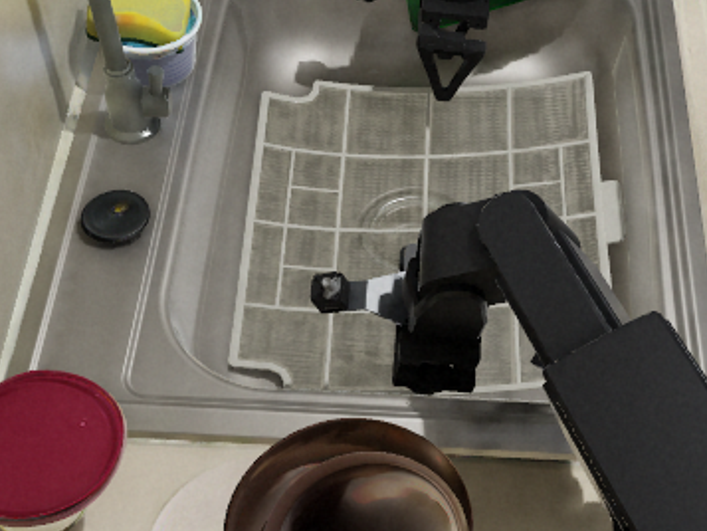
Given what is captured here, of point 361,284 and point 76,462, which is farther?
point 361,284

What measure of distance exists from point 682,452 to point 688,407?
29mm

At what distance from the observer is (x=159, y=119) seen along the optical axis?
108.0 cm

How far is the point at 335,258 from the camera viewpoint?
1.135m

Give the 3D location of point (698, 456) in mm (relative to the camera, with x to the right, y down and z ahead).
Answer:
(193, 107, 639)

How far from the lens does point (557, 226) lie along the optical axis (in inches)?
31.95

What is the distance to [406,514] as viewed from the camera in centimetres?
72.8

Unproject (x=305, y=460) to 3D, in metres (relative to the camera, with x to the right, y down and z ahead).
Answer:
(-0.030, 0.122, 0.717)

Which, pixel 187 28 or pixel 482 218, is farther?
pixel 187 28

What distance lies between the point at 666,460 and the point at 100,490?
1.215 ft

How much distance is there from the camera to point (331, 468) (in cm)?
68.9

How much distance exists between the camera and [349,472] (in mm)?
698

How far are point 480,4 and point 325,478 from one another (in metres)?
0.617

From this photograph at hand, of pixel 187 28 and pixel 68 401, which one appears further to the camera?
pixel 187 28

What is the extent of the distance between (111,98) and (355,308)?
0.300 m

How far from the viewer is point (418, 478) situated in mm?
692

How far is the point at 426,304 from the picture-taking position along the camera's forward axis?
2.806ft

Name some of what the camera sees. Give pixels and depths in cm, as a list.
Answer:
- black sink stopper (100,212): 100.2 cm
